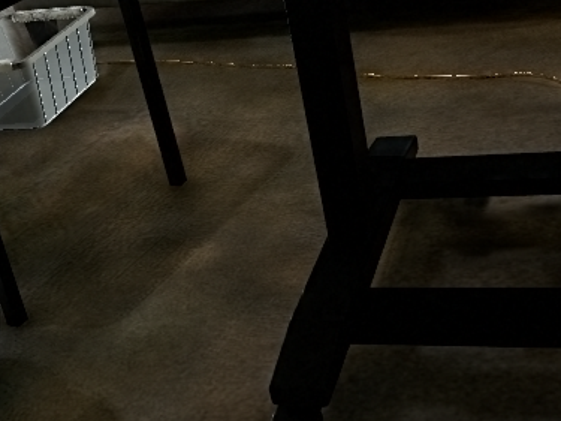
Prompt: Now find how far point column 69, row 238 is from the plastic storage box at column 33, row 69.
Response: 0.54 meters

Prompt: How far off is the plastic storage box at column 33, row 69 from whoever took this picture?
Response: 2.08 meters

Prompt: What depth does the camera see point column 204, row 45 at?
Response: 2.41 meters

Prompt: In terms of depth, which comes first from the camera: point column 130, row 125 or point column 69, row 238?
Response: point column 69, row 238

Prompt: If you measured straight from point column 442, row 319 to point column 96, row 3 with a ruler, what would you get?
Response: 1.54 meters

